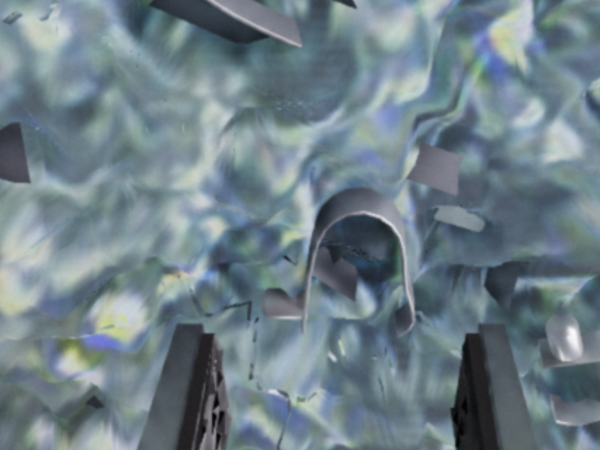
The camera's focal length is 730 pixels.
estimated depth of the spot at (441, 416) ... 15.1 centimeters
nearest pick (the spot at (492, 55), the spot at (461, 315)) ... The spot at (492, 55)
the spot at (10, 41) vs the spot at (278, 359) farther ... The spot at (278, 359)
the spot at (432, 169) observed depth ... 12.7 centimeters
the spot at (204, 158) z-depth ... 11.8 centimeters
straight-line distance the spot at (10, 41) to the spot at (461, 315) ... 10.1 centimeters
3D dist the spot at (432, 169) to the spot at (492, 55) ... 2.3 centimeters
